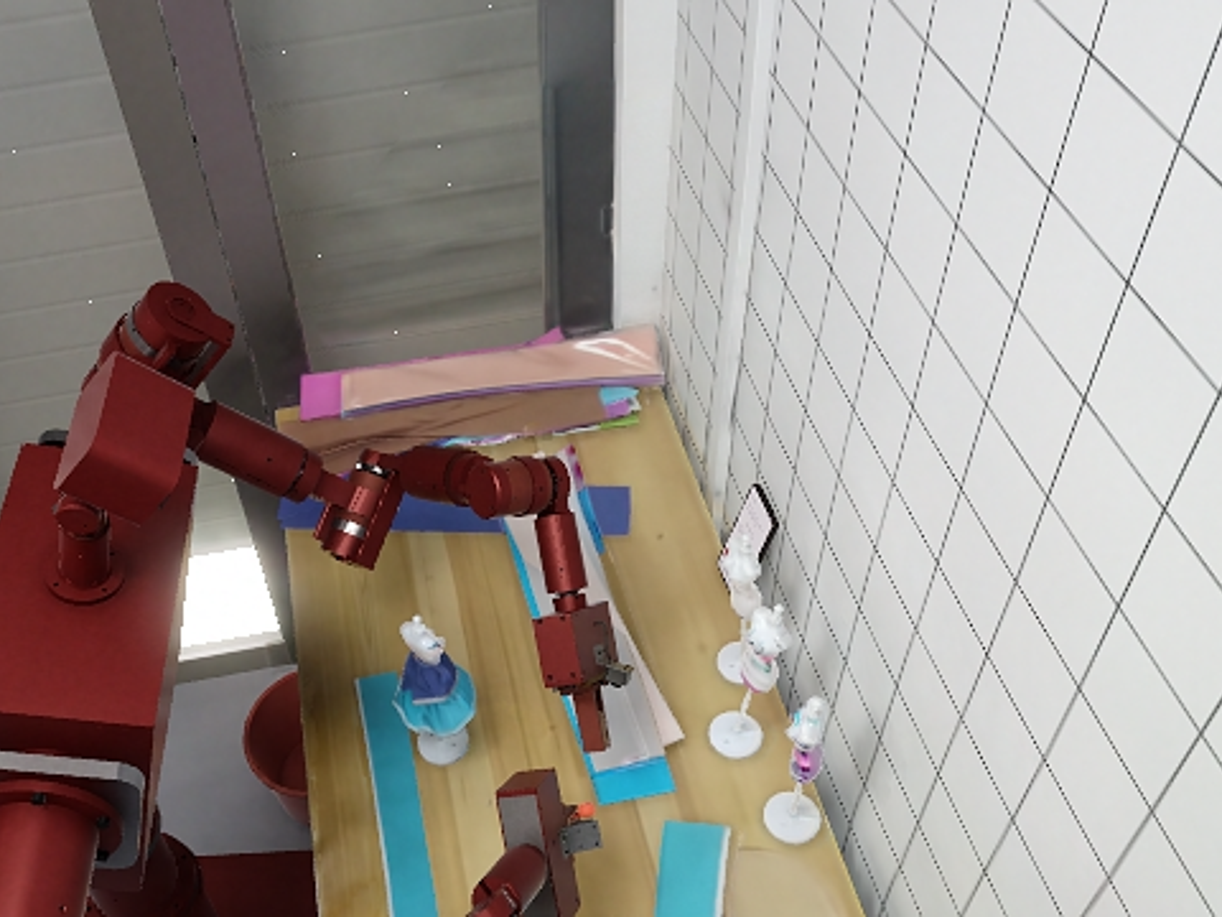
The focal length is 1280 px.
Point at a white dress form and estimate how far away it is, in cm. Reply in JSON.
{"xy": [444, 719], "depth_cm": 147.2}
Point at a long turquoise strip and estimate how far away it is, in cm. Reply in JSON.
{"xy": [395, 752], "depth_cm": 158.9}
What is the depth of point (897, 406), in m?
1.175
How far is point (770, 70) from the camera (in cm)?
134.9
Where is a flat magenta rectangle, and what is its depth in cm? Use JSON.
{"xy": [314, 385], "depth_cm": 203.8}
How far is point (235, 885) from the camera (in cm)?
203.7
